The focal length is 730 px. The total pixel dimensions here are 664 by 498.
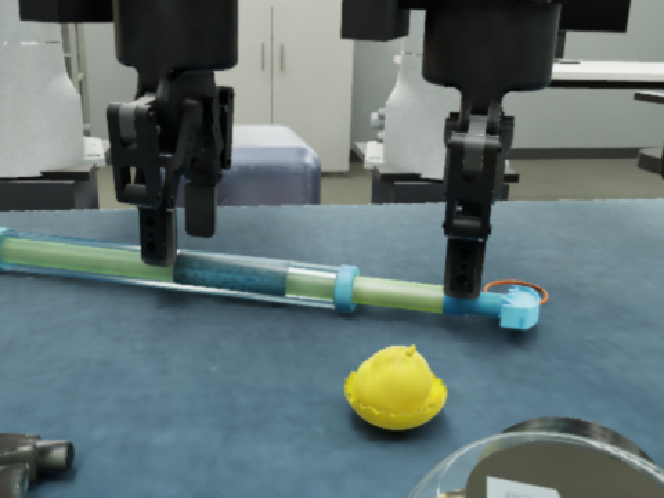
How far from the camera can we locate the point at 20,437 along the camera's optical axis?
300mm

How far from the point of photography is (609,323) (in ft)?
1.556

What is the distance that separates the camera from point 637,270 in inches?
22.70

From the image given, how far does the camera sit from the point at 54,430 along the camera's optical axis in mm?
336

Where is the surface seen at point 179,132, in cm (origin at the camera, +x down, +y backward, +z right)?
(-7.1, -44.7, -9.3)

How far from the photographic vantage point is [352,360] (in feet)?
1.353

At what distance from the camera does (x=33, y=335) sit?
43.1 cm

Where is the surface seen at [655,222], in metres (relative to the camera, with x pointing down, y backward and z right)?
(-0.027, -0.719, 0.321)

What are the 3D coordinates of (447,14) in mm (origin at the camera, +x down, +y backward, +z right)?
(-126, -391, 62)

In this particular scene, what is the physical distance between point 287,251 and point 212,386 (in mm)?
228

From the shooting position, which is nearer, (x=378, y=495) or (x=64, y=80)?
(x=378, y=495)

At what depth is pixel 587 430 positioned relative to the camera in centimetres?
22.8

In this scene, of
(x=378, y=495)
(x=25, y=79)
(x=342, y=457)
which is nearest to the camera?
(x=378, y=495)

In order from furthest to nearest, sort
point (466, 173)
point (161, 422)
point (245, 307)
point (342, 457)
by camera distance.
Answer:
point (245, 307), point (466, 173), point (161, 422), point (342, 457)

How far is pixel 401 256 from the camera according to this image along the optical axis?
1.938 feet

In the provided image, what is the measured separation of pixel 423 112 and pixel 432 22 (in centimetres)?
45.4

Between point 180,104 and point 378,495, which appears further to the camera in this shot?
point 180,104

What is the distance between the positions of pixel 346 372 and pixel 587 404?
0.415ft

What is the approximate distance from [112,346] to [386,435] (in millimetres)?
174

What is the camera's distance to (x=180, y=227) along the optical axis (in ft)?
2.126

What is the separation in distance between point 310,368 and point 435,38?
0.640ft

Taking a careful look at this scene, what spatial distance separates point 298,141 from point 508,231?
34.1cm
